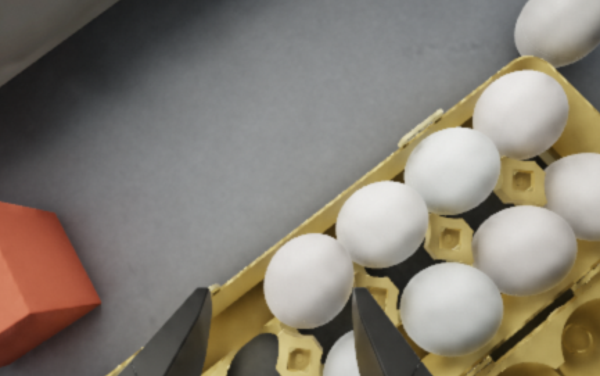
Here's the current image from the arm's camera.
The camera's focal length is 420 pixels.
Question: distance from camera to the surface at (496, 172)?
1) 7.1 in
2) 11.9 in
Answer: 1

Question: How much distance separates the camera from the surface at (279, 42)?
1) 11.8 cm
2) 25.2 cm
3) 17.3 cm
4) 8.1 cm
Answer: 2

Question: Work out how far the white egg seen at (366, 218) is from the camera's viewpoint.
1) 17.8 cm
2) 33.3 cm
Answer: 1

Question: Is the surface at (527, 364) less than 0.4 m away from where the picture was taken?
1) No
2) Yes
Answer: 2

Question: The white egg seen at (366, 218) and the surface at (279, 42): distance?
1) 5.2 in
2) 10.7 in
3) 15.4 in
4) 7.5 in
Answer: 1

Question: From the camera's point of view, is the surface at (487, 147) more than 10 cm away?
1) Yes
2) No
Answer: 1

